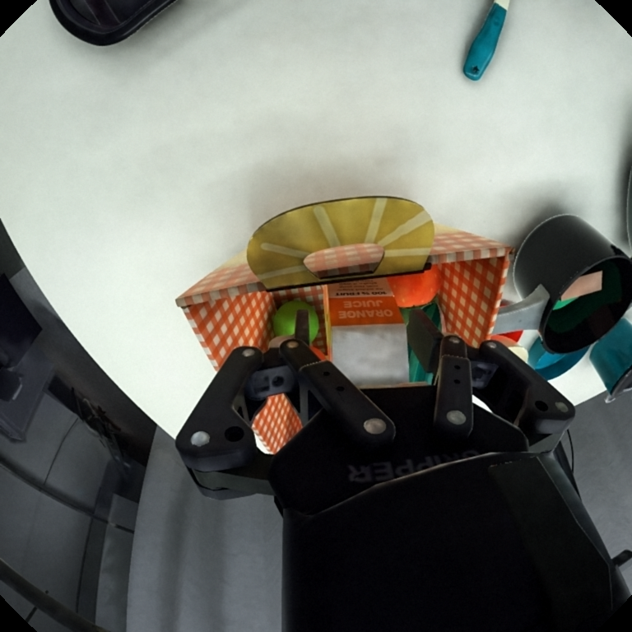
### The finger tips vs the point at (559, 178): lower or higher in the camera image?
lower

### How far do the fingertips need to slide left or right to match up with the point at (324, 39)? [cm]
2 centimetres left

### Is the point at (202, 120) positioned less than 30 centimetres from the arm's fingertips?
yes

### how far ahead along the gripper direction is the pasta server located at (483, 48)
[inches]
approx. 1 inch

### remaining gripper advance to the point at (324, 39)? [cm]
approx. 4 centimetres

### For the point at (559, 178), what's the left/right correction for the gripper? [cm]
20 centimetres right

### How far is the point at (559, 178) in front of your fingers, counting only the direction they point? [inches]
approx. 2 inches

